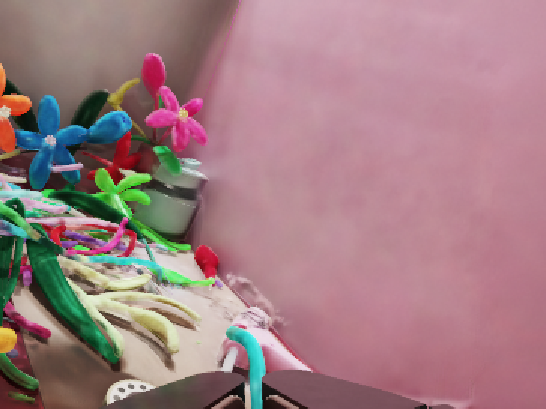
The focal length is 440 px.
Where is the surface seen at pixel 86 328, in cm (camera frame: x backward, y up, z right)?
(-30.9, -8.9, -13.4)

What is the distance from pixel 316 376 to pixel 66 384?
186 millimetres

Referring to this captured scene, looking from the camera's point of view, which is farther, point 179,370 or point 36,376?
point 179,370

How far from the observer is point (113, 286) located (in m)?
0.381

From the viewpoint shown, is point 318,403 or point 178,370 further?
point 178,370

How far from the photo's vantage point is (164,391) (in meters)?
0.136

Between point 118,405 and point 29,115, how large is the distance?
49.0 centimetres

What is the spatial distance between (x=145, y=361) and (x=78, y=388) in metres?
0.062

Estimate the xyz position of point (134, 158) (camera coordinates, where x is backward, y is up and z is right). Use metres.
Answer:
(-0.588, 0.061, -0.185)

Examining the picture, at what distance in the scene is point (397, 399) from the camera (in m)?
0.126

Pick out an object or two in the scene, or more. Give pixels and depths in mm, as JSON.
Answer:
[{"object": "pink flowers", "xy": [160, 90], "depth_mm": 575}, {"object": "green plant", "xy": [109, 200], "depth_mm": 515}, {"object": "blue flower", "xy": [53, 146], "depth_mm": 484}]

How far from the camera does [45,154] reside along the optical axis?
48.2cm

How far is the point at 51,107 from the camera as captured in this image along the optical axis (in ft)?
1.597

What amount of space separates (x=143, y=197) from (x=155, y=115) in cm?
10.5

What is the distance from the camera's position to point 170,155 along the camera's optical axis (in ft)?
1.910

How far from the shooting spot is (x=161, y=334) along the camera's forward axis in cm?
33.8

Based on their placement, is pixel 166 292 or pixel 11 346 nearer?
pixel 11 346

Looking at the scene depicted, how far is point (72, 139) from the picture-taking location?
0.500 m
